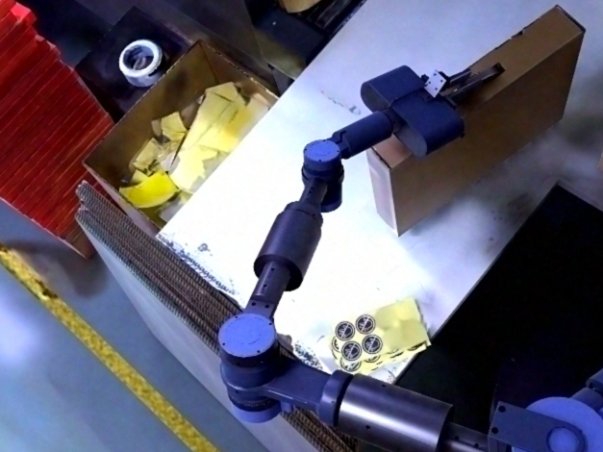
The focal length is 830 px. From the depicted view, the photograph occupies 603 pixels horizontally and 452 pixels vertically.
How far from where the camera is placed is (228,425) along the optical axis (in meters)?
2.37

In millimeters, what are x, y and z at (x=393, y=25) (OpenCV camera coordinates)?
(210, -459, 1920)

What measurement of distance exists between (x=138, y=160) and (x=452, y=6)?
936 mm

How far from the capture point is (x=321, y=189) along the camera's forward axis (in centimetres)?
125.1

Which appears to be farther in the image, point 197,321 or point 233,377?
point 197,321

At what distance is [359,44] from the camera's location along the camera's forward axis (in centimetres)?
191.6

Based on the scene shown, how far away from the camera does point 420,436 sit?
3.186 ft

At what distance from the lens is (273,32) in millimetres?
1948

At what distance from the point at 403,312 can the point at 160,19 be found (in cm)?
128.5

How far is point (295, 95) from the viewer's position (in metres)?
1.89

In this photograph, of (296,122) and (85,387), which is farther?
(85,387)

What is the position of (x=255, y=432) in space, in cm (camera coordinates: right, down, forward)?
(-12.5, 55.8, 224.2)

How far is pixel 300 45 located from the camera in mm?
1919

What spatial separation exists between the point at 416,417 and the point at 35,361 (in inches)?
73.10

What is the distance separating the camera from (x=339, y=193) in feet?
4.28

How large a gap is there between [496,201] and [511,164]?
8.7cm

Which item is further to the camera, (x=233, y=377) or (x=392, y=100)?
(x=392, y=100)

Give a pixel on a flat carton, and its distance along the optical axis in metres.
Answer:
[201,315], 1.714 metres
